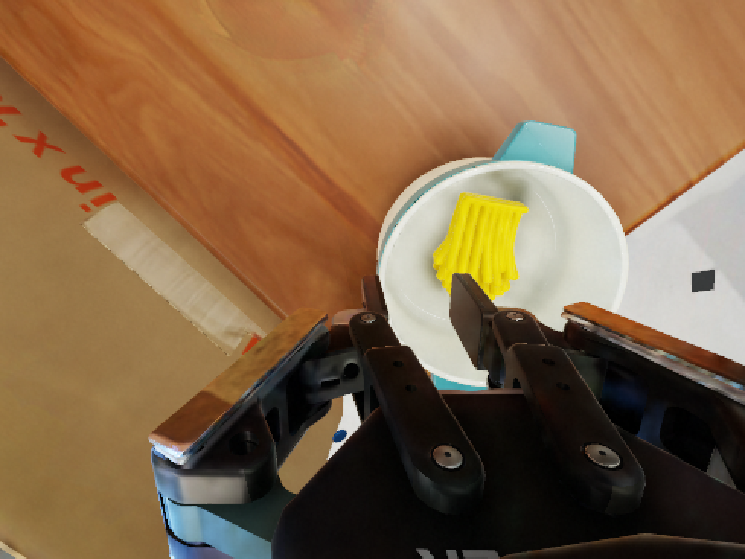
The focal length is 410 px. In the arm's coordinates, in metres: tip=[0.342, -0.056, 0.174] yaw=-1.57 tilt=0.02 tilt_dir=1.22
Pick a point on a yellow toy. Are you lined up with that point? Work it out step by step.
Yellow toy: at (470, 230)
Going straight down, the gripper lands at: (390, 232)
Error right in the picture: about 0.045 m
Error up in the picture: about 0.005 m
Picture right, in the arm's axes = (cos(yaw), sin(yaw)) = (cos(-1.57), sin(-1.57)) = (0.001, -1.000)
Picture up, in the arm's axes = (-sin(yaw), cos(yaw)) = (1.000, 0.001)
Move = error right * picture right + error up * picture up = 0.045 * (0.001, -1.000) + 0.005 * (1.000, 0.001) = (0.005, -0.045) m
Target = tip + move = (0.342, -0.056) + (0.005, -0.045) = (0.347, -0.101) m
Length of the move = sqrt(0.005^2 + (-0.045)^2) = 0.045 m
Lined up (within 0.02 m)? 0.045 >= 0.02, so no
